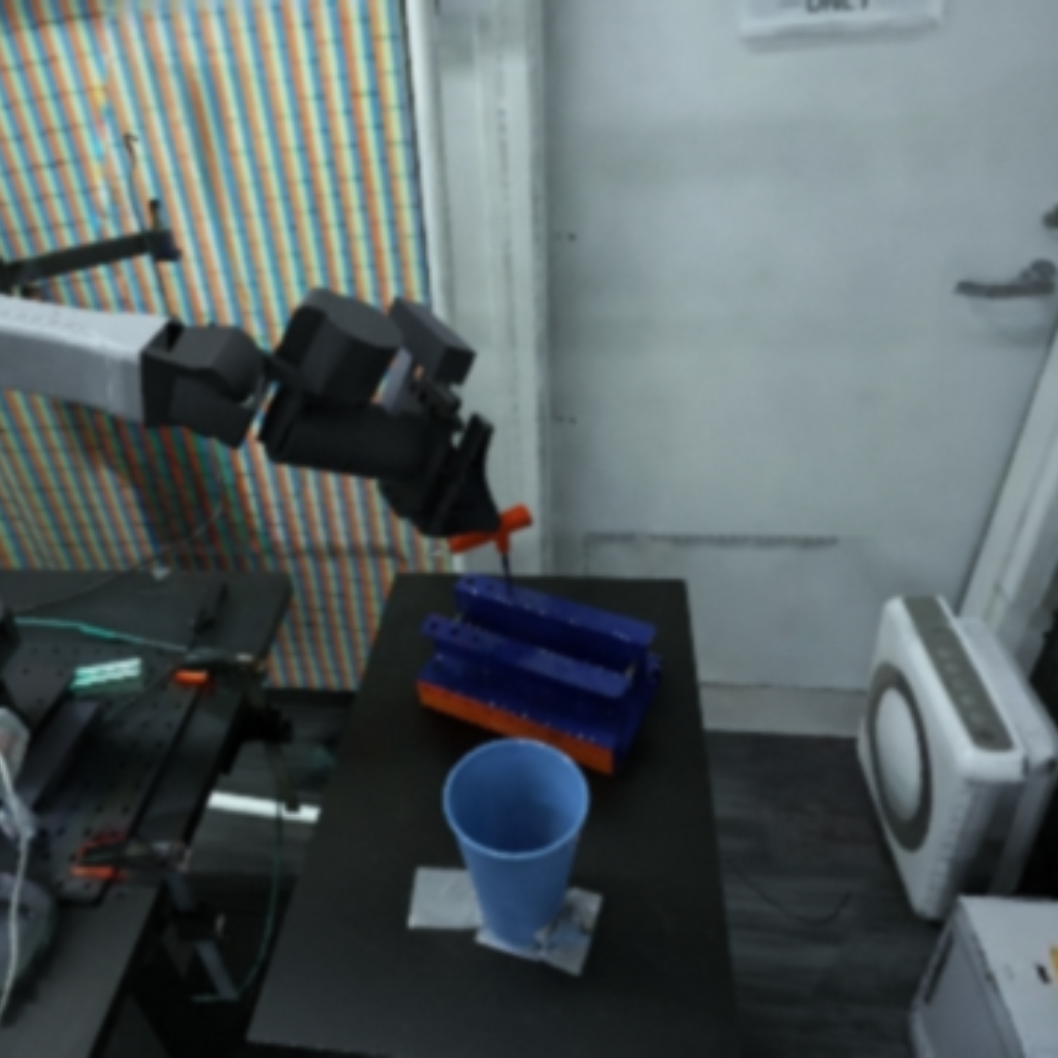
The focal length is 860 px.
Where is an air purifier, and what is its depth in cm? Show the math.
Pixel: (933, 683)
Edges: (908, 597), (1012, 890)
Apparent size = sqrt((1012 - 908)**2 + (890 - 597)**2) = 311 px
Real size ~ 53.3 cm
Distance from the camera = focal length * real size / apparent size = 860 * 53.3 / 311 = 147.4 cm
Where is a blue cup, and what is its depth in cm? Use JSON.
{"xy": [512, 815], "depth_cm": 61.4}
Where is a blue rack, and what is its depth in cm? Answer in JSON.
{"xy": [533, 656], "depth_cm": 72.1}
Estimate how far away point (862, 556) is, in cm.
181.1
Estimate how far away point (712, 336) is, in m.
1.58
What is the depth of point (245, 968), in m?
1.47
